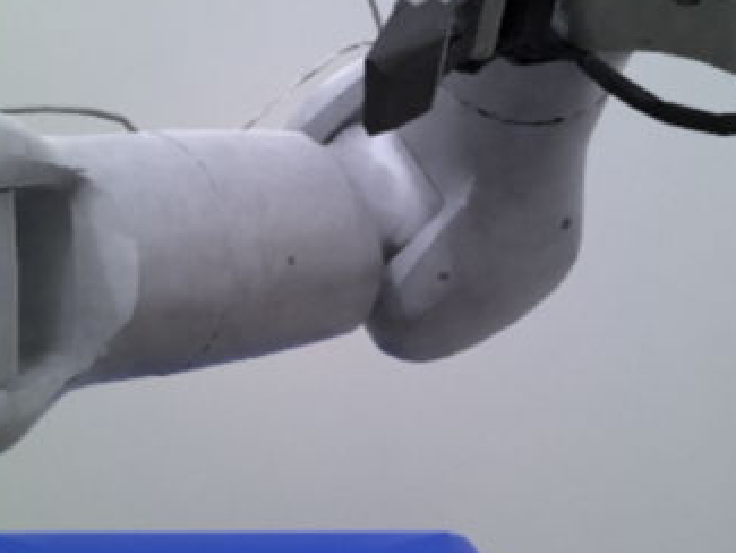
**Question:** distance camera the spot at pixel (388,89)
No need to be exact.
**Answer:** 43 centimeters

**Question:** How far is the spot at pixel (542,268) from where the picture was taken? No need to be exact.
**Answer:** 85 centimeters

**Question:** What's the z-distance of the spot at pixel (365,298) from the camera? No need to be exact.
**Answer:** 82 centimeters

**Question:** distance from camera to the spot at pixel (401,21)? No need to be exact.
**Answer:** 44 centimeters

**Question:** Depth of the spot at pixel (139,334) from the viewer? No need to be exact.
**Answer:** 72 centimeters

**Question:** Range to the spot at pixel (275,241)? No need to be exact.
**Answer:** 77 centimeters

